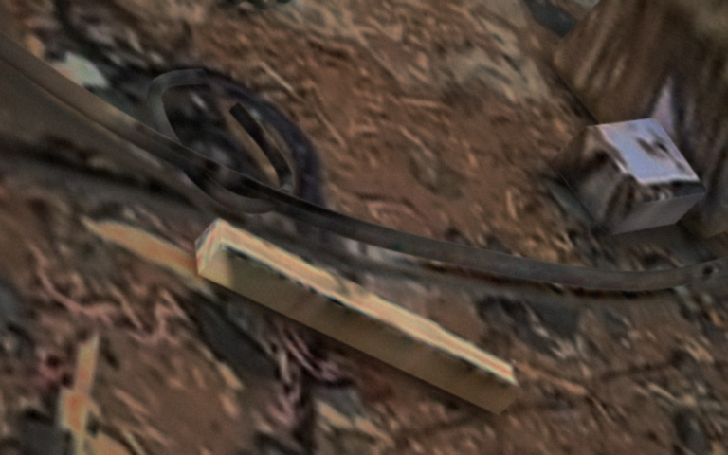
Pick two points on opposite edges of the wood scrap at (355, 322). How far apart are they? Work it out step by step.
Physical size: about 2.0 cm
Opposite edges: (346, 342), (371, 291)
Size in the image = sqrt((371 - 346)^2 + (342 - 291)^2) = 57 px
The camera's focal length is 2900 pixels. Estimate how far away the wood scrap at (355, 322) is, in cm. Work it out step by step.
Distance = focal length * physical size / size in the image = 2900 * 2.0 / 57 = 101.8 cm
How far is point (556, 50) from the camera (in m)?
1.192
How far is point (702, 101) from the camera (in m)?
1.162
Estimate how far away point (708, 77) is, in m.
1.159
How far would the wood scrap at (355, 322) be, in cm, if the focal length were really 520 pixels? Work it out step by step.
Distance = focal length * physical size / size in the image = 520 * 2.0 / 57 = 18.2 cm
